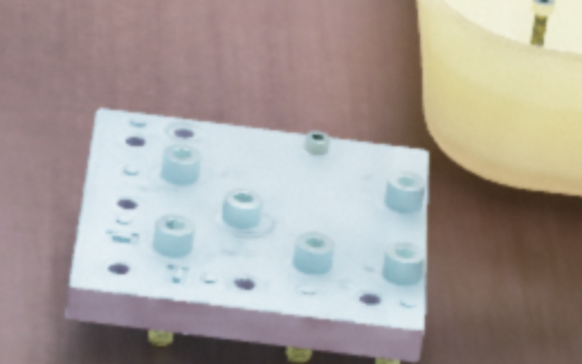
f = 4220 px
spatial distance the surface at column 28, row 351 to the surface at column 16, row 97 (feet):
0.5
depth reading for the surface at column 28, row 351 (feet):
4.3
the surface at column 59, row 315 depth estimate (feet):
4.4
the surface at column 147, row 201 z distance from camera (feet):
4.4
